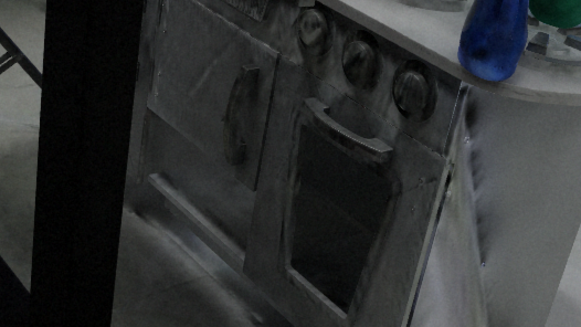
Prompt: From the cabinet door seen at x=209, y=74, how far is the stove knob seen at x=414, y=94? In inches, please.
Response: 13.5

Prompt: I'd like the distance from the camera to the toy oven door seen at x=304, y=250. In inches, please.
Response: 41.8

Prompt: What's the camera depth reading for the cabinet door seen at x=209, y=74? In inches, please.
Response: 44.4

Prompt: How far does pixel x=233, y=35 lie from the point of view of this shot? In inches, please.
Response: 42.4

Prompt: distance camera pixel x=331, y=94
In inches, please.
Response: 38.0

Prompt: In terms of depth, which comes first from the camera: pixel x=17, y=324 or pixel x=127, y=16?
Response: pixel x=127, y=16

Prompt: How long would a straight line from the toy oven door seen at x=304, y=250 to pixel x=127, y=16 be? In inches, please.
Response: 15.5

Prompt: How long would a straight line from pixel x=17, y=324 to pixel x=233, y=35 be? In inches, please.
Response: 15.7

